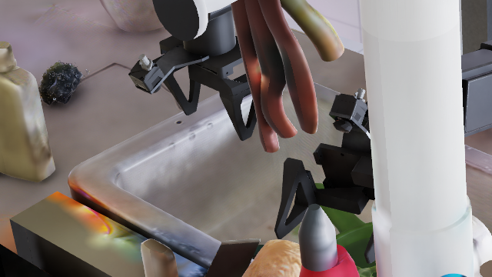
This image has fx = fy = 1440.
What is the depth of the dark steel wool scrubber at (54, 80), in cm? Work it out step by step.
Physical size ≈ 4.7 cm
Edges: (44, 72), (72, 93)
Size in the image = sqrt((72 - 44)^2 + (93 - 72)^2) = 35 px
Distance = focal length * physical size / size in the image = 1440 * 4.7 / 35 = 193.4 cm
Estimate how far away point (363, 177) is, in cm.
141.8
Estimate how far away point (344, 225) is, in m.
1.613
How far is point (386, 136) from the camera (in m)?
1.125
